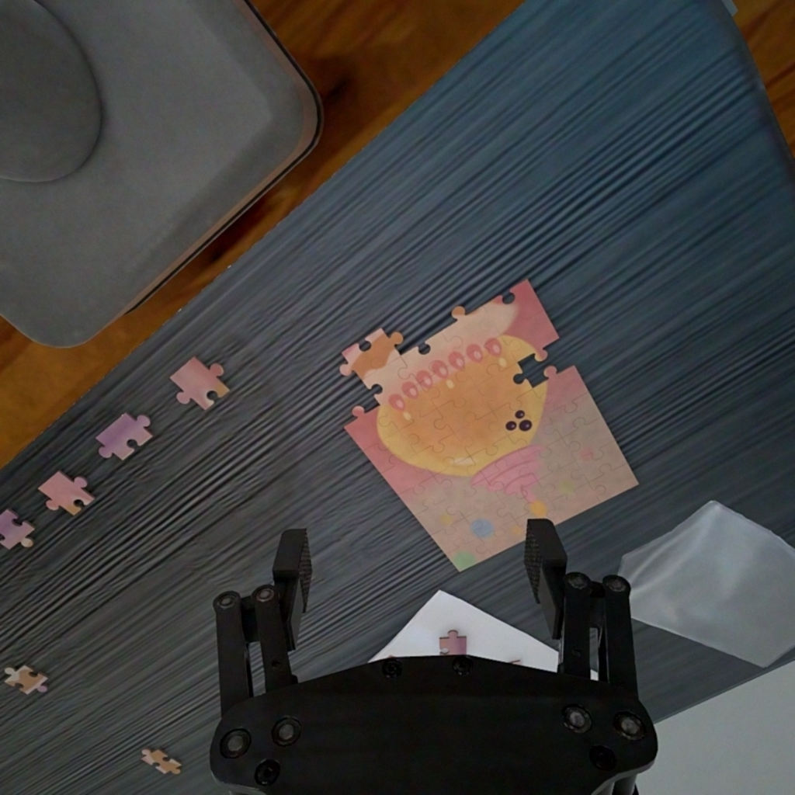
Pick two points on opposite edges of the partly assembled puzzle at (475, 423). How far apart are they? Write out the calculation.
True span ≈ 10.2 cm
Edges: (382, 475), (575, 369)
Apparent span = √((575 − 382)² + (475 − 369)²) = 220 px
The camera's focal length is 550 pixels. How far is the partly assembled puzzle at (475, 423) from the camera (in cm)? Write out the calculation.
Depth = focal length × true span / apparent span = 550 × 10.2 / 220 = 25.5 cm
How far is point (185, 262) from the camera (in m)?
0.84
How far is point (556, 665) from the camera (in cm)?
33.3
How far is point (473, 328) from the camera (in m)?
0.23
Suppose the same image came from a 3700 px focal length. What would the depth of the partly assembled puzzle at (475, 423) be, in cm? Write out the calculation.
Depth = focal length × true span / apparent span = 3700 × 10.2 / 220 = 171.5 cm
